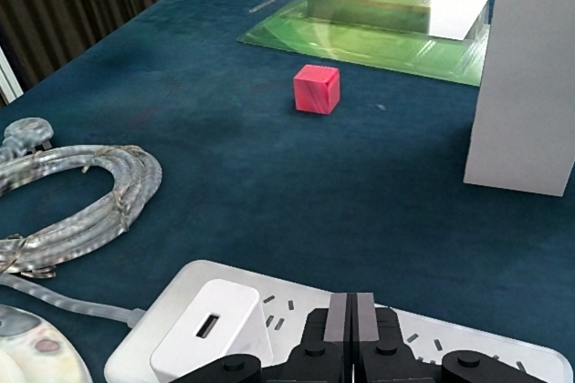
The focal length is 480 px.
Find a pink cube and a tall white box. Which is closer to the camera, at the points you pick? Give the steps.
Pink cube: pixel (324, 89), depth ~ 47.6 cm
Tall white box: pixel (531, 125), depth ~ 36.0 cm
Depths: 36.0 < 47.6
Closer to the camera: tall white box
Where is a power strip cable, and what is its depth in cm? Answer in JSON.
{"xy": [40, 291], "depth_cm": 31.6}
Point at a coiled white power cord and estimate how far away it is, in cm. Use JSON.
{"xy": [57, 241], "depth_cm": 33.5}
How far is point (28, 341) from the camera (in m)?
0.265
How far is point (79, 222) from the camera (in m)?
0.341
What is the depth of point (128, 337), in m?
0.262
